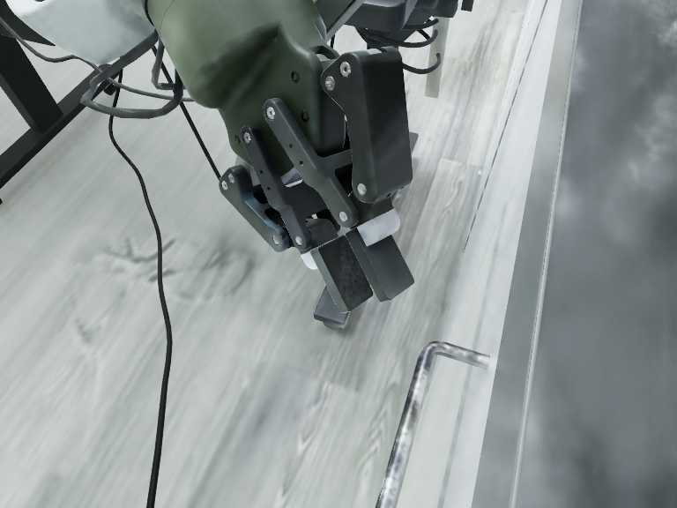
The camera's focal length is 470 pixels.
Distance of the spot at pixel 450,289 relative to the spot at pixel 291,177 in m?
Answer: 0.918 m
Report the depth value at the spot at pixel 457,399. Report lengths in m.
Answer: 0.309 m
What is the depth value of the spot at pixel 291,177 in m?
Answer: 0.230 m
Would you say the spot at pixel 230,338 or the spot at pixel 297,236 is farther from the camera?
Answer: The spot at pixel 230,338
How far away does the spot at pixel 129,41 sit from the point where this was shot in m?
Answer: 0.253 m
